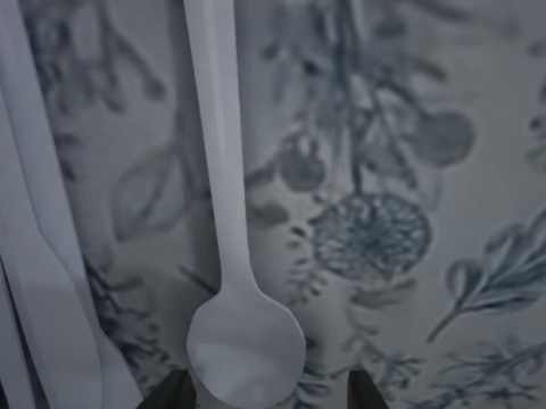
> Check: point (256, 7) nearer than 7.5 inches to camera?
Yes
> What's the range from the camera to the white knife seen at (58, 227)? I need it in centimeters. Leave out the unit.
12.0
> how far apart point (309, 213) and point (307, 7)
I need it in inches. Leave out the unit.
1.9
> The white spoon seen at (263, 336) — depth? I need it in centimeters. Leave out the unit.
14.0
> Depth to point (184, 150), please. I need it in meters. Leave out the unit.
0.111
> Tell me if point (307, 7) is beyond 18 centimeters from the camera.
No
